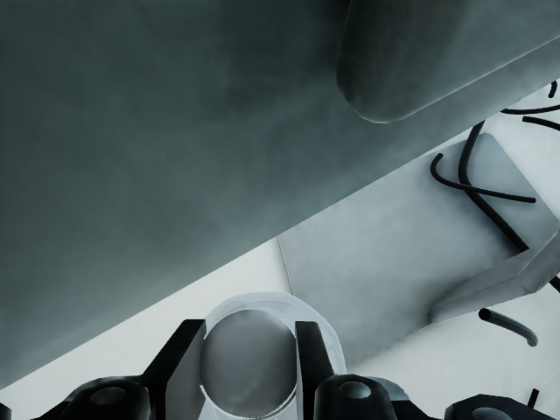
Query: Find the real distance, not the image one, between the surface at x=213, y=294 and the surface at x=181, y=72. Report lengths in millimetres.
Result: 256 millimetres
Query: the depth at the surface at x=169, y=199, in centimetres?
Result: 12.4 centimetres
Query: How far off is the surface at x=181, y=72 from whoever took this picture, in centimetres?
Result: 8.3 centimetres
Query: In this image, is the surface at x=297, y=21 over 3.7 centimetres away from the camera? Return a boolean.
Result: true
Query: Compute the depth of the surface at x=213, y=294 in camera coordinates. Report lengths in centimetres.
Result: 31.7 centimetres
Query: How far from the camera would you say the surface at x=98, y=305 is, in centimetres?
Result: 16.8 centimetres
